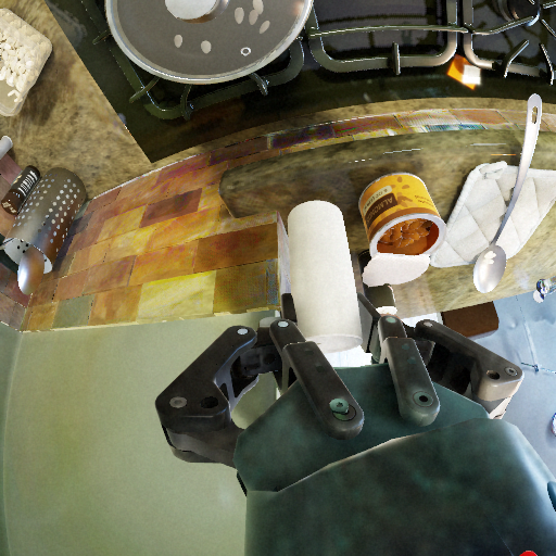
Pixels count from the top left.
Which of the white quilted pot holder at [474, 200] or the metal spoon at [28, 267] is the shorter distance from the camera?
The white quilted pot holder.
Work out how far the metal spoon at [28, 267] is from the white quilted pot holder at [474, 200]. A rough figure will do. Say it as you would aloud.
Sixty-two centimetres.
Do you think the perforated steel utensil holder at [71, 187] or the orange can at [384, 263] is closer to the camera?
The orange can.
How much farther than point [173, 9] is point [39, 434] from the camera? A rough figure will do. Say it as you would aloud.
Twelve centimetres.
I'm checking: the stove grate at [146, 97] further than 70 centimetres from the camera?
No.
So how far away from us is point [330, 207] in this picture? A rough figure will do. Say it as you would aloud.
Seventeen centimetres.
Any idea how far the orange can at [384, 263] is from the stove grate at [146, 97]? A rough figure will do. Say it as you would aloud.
Thirty-seven centimetres.
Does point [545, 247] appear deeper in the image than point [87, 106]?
Yes.
